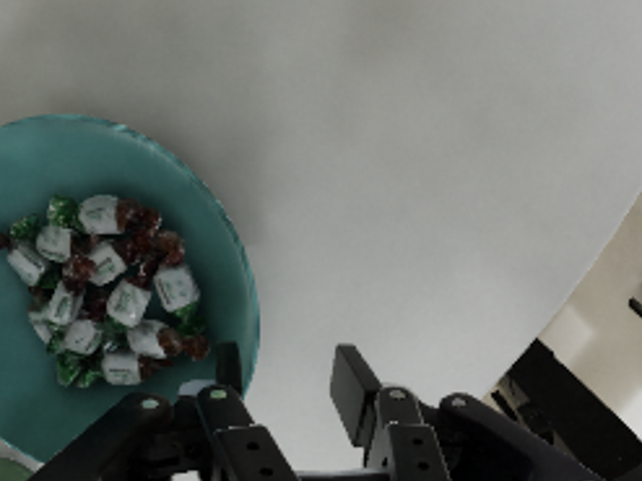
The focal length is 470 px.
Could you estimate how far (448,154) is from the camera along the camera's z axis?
0.234 m

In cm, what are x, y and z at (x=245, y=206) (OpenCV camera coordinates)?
(-3.8, -1.7, 23.2)

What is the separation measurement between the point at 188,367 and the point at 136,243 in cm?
7.2

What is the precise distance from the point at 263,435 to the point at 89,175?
178 mm

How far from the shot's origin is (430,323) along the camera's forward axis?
9.84 inches

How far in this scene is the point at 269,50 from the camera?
0.716ft

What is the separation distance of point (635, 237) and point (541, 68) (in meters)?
1.249

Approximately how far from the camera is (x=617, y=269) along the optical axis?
1.187 metres

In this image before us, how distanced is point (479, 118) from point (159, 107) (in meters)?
0.164

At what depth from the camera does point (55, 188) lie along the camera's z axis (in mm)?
215

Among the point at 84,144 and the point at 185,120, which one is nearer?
the point at 84,144

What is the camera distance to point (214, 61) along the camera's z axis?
217mm

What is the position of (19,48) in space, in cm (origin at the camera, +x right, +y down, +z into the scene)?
(-16.1, -11.4, 20.6)

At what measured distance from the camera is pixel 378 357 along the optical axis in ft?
0.827

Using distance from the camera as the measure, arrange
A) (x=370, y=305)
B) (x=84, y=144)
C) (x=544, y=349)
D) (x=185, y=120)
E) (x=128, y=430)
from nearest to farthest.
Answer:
1. (x=128, y=430)
2. (x=84, y=144)
3. (x=185, y=120)
4. (x=370, y=305)
5. (x=544, y=349)

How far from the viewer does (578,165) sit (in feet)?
0.783

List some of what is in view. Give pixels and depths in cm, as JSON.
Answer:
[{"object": "wrapped mint", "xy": [81, 328], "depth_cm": 22.0}, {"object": "teal bowl", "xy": [1, 344], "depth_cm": 21.1}]

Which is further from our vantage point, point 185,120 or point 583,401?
point 583,401
